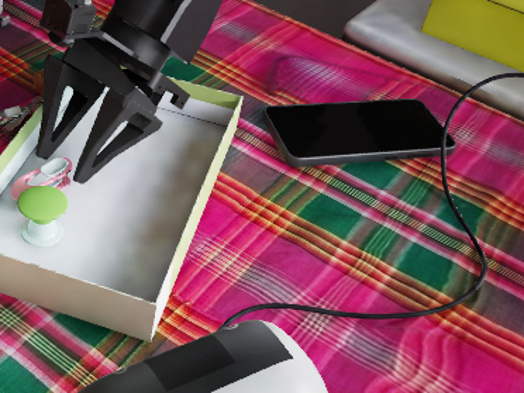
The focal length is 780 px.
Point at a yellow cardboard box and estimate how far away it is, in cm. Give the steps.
Location: (485, 33)
Opposite edges: (490, 59), (507, 8)
Size in the image = √((507 − 490)² + (59 − 8)²) = 54 px
Physical size ≈ 5.8 cm
Distance from the camera = focal length × physical size ÷ size in the image = 780 × 5.8 ÷ 54 = 83.8 cm
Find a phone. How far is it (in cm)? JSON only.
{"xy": [368, 137], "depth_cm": 69.7}
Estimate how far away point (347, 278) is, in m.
0.574
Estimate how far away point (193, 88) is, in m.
0.683
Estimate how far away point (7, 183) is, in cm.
60.5
